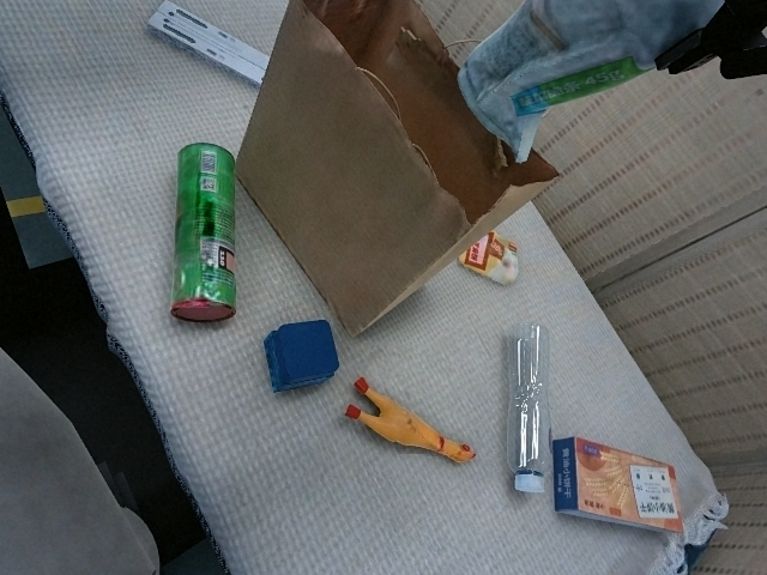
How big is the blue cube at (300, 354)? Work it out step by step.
Physical size ≈ 8.2 cm
Edges: (267, 361), (335, 347)
Apparent size = √((335 - 267)² + (361 - 347)²) = 69 px
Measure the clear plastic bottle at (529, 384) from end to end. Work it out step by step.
Physical size ≈ 20.9 cm
Edges: (529, 322), (529, 474)
Apparent size = 474 - 322 = 152 px
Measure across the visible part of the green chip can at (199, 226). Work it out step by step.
Physical size ≈ 6.5 cm
Edges: (174, 226), (234, 226)
Apparent size = 234 - 174 = 60 px
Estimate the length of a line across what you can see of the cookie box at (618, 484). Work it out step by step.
Physical size ≈ 10.3 cm
Edges: (611, 522), (625, 450)
Apparent size = √((625 - 611)² + (522 - 450)²) = 73 px
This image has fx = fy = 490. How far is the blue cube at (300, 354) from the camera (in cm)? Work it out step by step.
Depth = focal length × physical size / apparent size = 490 × 8.2 / 69 = 58.2 cm
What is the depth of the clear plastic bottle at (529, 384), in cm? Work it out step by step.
Depth = focal length × physical size / apparent size = 490 × 20.9 / 152 = 67.4 cm
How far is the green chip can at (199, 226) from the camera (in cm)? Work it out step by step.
Depth = focal length × physical size / apparent size = 490 × 6.5 / 60 = 53.1 cm
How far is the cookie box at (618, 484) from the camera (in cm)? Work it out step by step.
Depth = focal length × physical size / apparent size = 490 × 10.3 / 73 = 69.1 cm
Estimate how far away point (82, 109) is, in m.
0.60
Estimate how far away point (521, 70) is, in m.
0.33
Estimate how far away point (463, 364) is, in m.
0.71
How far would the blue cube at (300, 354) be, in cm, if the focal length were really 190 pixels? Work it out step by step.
Depth = focal length × physical size / apparent size = 190 × 8.2 / 69 = 22.6 cm
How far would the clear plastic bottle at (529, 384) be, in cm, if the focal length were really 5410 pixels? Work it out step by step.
Depth = focal length × physical size / apparent size = 5410 × 20.9 / 152 = 743.9 cm
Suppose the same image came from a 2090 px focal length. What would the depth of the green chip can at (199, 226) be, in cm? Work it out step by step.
Depth = focal length × physical size / apparent size = 2090 × 6.5 / 60 = 226.4 cm
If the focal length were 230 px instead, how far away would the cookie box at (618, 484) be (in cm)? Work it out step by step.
Depth = focal length × physical size / apparent size = 230 × 10.3 / 73 = 32.5 cm
